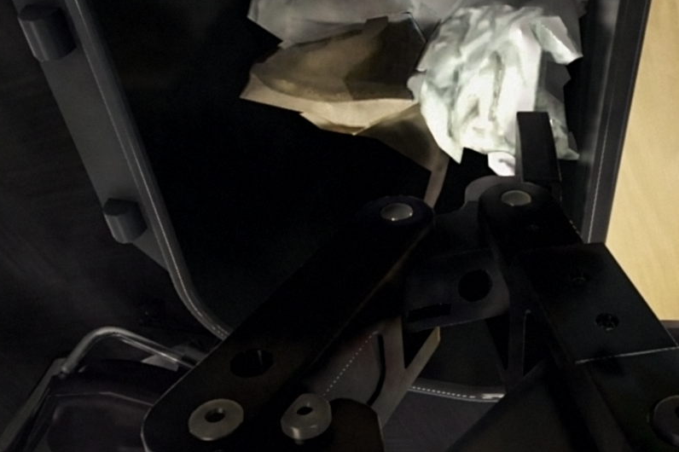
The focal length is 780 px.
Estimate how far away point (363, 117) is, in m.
0.23
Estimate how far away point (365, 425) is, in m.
0.09
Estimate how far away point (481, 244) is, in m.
0.12
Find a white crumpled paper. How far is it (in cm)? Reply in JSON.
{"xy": [513, 37], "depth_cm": 20.1}
